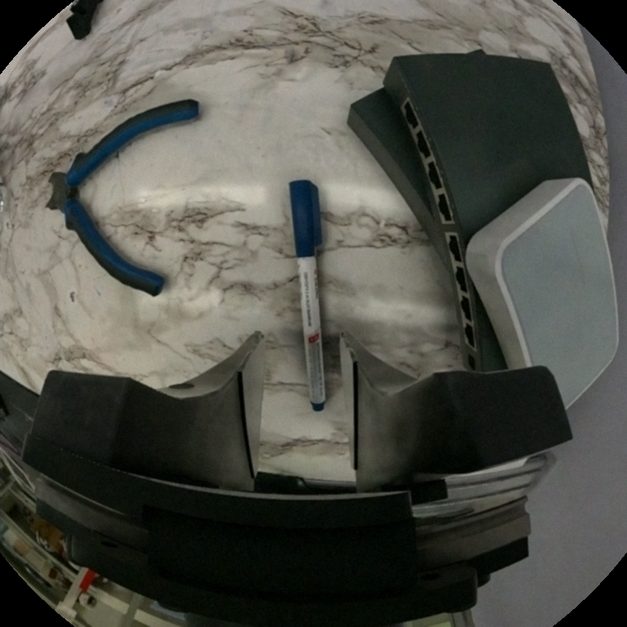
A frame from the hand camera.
The pliers lies roughly 14.8 cm from the fingertips.
The dark grey network switch seen at 370,121 lies to the gripper's right.
The sideways correction needed to align the end effector with the marker seen at 310,281 is 0.5 cm right.
Relative to the jaws, the side-to-side position of pixel 431,277 is 7.8 cm right.
